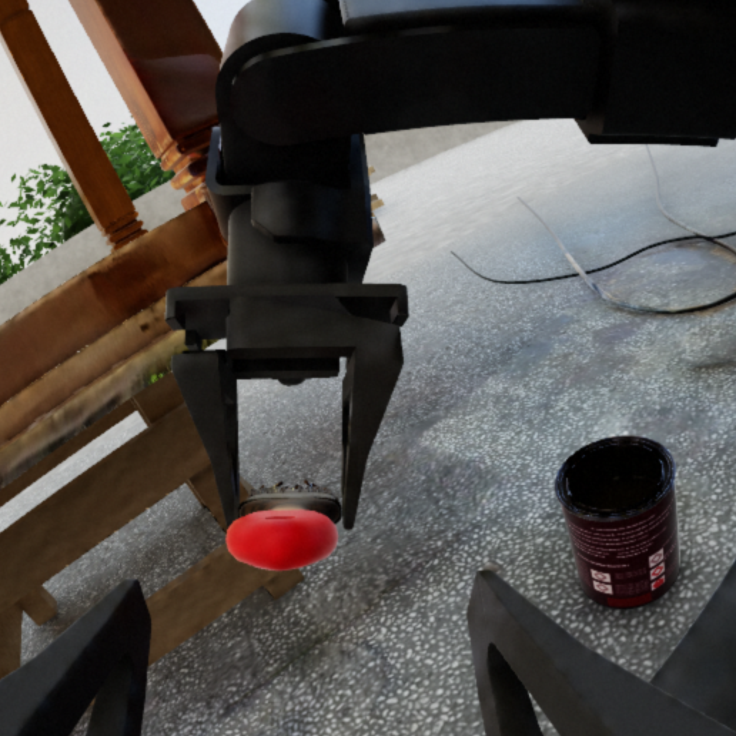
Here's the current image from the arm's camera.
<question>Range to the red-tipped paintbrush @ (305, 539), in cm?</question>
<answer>11.3</answer>
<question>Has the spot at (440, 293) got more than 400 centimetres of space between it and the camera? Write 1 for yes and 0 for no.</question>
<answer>0</answer>
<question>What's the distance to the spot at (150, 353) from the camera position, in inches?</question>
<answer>14.2</answer>
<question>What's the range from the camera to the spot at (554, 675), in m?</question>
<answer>0.067</answer>
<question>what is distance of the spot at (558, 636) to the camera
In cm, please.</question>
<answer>7.5</answer>
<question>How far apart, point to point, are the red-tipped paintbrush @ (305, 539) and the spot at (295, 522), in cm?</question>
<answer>0.5</answer>
